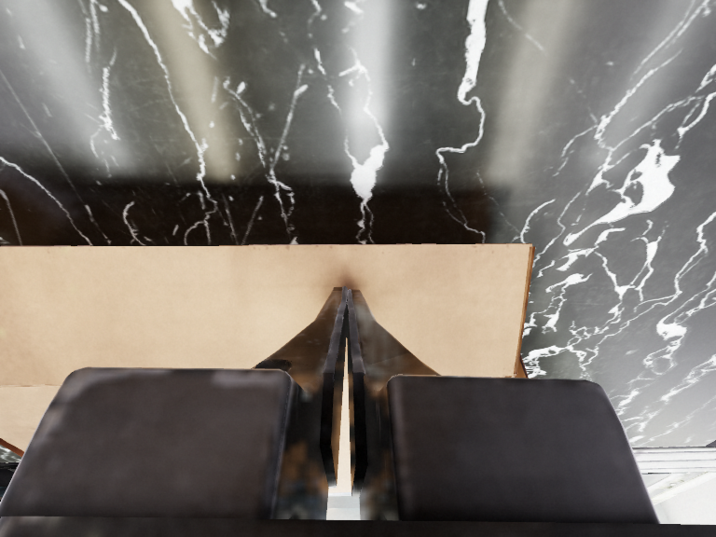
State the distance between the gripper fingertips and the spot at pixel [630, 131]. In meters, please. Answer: roughly 0.128 m
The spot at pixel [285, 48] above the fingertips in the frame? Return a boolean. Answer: True.
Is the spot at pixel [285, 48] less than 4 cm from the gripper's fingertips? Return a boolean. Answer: False
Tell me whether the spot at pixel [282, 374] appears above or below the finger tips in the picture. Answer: The spot at pixel [282, 374] appears below the finger tips in the picture.
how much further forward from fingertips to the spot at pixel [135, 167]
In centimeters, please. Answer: Around 4.6 cm forward.
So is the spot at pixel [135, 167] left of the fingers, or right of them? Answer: Should be left.
